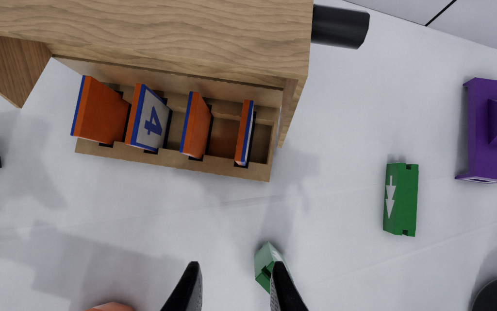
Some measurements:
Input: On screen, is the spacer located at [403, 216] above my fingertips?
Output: Yes.
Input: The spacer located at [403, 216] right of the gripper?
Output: Yes.
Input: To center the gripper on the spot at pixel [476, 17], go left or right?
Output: Right.
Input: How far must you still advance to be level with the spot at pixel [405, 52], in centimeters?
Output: ~21.9cm.
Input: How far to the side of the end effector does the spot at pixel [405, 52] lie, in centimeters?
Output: 17.9cm right.
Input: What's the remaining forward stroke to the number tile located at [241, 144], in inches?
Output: ~3.9in.
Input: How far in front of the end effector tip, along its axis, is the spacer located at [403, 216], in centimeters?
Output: ~11.7cm.
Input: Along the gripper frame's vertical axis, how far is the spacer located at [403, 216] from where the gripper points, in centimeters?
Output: 4.9cm down.
